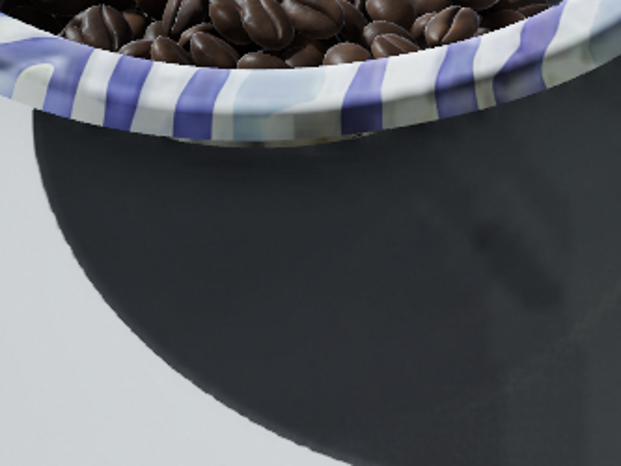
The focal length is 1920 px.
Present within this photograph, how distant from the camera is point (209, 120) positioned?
253 millimetres

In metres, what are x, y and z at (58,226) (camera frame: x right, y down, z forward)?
(-0.037, -0.001, 0.288)

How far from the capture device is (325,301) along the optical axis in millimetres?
279

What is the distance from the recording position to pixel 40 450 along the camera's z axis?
26.2 cm

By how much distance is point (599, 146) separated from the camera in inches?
11.81

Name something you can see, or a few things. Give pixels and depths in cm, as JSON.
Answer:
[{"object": "coffee bean", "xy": [426, 2], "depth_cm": 30.5}]

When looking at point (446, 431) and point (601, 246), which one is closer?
point (446, 431)

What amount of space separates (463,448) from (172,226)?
57 millimetres

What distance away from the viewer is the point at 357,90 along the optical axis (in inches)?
9.97

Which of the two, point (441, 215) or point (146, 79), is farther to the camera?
point (441, 215)

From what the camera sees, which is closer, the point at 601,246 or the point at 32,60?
the point at 32,60

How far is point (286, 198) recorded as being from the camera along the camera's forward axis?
29.2 centimetres

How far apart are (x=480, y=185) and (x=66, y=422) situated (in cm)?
7.4

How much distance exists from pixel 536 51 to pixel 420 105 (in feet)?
0.061

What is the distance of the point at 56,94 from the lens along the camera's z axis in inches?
10.07

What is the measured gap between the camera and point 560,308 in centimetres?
27.9

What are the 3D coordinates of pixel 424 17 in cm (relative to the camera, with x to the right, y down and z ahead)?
(1.8, -3.4, 30.2)
